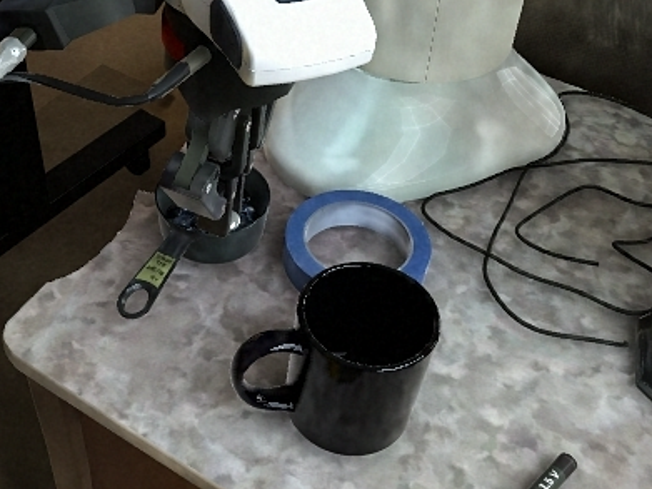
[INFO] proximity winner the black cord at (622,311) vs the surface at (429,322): The surface at (429,322)
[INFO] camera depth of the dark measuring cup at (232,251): 0.62 m
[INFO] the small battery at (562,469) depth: 0.54 m
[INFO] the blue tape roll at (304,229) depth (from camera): 0.64 m
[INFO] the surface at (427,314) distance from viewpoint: 0.51 m
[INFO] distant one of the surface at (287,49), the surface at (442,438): The surface at (442,438)
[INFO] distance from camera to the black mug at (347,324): 0.56 m
